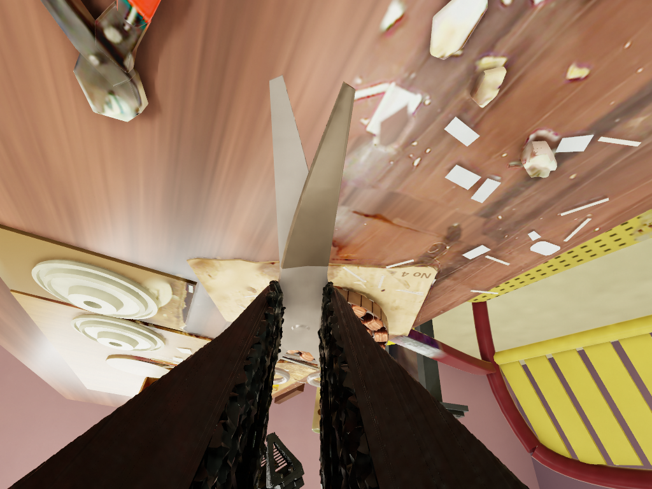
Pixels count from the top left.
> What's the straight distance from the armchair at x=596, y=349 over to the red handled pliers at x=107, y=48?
37.0 inches.
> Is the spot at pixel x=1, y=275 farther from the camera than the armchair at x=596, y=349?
No.
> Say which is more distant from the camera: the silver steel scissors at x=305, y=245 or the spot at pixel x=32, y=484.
The silver steel scissors at x=305, y=245.
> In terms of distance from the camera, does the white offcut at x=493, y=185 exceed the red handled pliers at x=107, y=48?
Yes.
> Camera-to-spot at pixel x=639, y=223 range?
23.2 inches.
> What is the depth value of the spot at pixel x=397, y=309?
13.7 inches.
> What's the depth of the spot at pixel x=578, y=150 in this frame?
6.9 inches.
